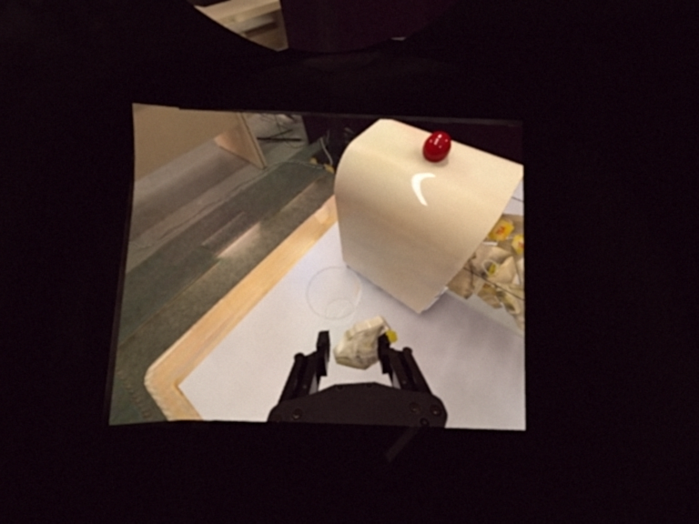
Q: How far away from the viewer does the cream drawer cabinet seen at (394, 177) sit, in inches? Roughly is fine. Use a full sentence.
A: The cream drawer cabinet seen at (394, 177) has a depth from the camera of 8 inches.
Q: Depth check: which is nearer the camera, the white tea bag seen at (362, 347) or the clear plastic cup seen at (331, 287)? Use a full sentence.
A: Depth-wise, of the white tea bag seen at (362, 347) and the clear plastic cup seen at (331, 287), the nearer is the white tea bag.
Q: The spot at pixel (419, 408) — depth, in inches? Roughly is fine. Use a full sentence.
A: The spot at pixel (419, 408) appears at a camera distance of 4 inches.
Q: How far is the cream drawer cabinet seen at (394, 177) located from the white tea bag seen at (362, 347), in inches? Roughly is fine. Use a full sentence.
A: A string stretched from the cream drawer cabinet seen at (394, 177) to the white tea bag seen at (362, 347) would measure 6 inches.
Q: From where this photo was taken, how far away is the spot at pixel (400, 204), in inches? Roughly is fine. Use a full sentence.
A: In this image, the depth of the spot at pixel (400, 204) is roughly 8 inches.
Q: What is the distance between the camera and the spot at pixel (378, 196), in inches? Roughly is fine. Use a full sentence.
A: The camera is separated from the spot at pixel (378, 196) by 8 inches.
